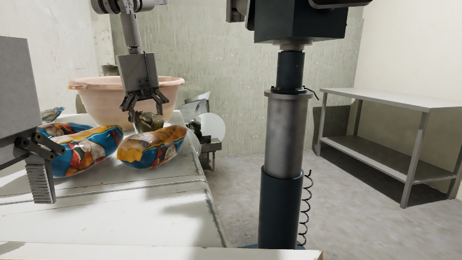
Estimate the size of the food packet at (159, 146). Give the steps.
Physical span ≈ 16.5 cm
Edge pixels: (116, 157), (184, 141)
Span in the image = √((184 − 116)² + (157 − 141)²) = 70 px
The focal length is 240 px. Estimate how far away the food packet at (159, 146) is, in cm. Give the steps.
Distance from the camera = focal length × physical span / span in the image = 240 × 16.5 / 70 = 56.6 cm
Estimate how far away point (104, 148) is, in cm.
53.9
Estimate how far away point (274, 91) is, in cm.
76.8
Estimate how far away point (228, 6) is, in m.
1.030
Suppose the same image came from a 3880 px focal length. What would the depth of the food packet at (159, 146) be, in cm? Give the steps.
Distance from the camera = focal length × physical span / span in the image = 3880 × 16.5 / 70 = 914.6 cm
